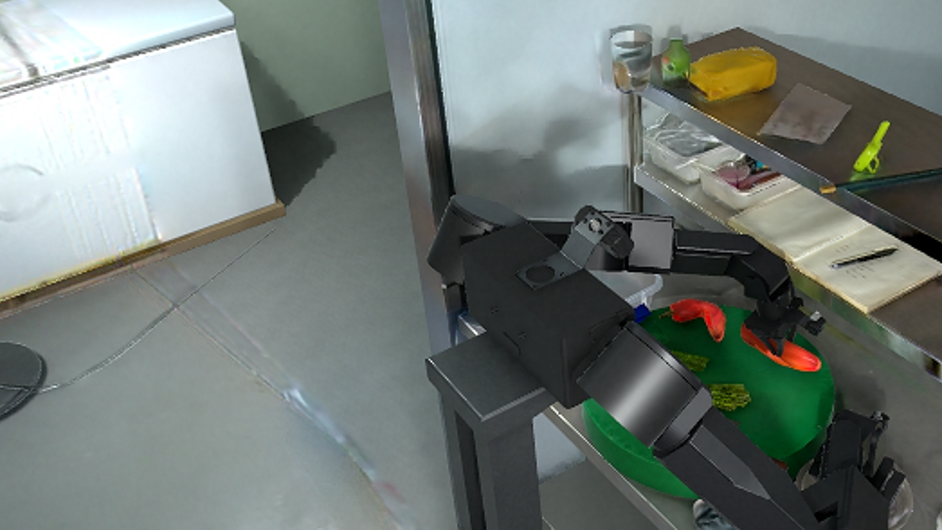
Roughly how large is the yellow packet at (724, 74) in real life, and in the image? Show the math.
True span ≈ 17.8 cm
Edges: (688, 84), (776, 62)
Span in pixels = √((776 − 688)² + (84 − 62)²) = 91 px
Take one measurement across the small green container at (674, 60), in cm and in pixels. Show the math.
True span ≈ 10.5 cm
Edges: (676, 38), (676, 89)
Span in pixels = 89 − 38 = 51 px
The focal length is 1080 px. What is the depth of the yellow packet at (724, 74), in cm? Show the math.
Depth = focal length × true span / span in pixels = 1080 × 17.8 / 91 = 211.3 cm
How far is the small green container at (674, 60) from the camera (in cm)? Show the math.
Depth = focal length × true span / span in pixels = 1080 × 10.5 / 51 = 222.4 cm
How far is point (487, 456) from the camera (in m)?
1.444
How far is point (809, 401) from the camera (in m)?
1.952
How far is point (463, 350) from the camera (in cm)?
149.9
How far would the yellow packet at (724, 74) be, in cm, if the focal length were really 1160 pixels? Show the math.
Depth = focal length × true span / span in pixels = 1160 × 17.8 / 91 = 226.9 cm
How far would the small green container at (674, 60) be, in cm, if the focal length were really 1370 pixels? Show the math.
Depth = focal length × true span / span in pixels = 1370 × 10.5 / 51 = 282.1 cm
